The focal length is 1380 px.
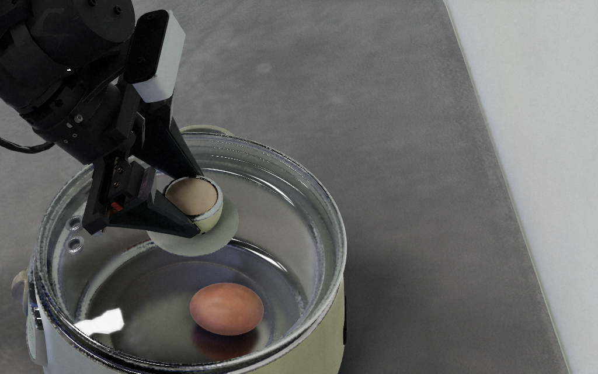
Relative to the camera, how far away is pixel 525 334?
3.908 feet

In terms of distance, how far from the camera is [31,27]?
0.887 metres

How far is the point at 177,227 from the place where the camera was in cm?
100.6

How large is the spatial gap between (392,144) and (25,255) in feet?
1.212

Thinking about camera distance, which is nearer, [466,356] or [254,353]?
[254,353]

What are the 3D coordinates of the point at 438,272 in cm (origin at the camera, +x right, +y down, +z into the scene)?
(12.5, 7.6, 123.7)

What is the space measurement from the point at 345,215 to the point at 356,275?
72mm

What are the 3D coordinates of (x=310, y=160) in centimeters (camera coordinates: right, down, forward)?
(1.1, -2.6, 132.9)

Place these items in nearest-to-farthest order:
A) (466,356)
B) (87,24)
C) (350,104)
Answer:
1. (87,24)
2. (466,356)
3. (350,104)

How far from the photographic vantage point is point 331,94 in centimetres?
139.3

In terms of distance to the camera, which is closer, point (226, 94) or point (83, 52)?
point (83, 52)

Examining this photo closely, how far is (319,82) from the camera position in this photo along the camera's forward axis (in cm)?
140.5

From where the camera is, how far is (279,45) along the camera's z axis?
144.1cm

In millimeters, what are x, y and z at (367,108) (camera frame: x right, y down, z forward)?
(68, -78, 1379)

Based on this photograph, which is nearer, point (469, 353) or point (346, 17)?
point (469, 353)

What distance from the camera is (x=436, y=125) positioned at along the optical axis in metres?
1.365

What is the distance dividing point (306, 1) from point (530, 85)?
357 mm

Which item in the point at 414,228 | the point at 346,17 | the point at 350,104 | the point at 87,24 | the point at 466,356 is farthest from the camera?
the point at 346,17

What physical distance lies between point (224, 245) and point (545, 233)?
0.331 m

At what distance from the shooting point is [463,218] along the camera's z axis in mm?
1282

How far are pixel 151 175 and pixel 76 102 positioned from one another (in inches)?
2.82

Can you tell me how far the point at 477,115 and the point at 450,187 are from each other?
4.12 inches

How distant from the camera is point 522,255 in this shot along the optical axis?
49.32 inches
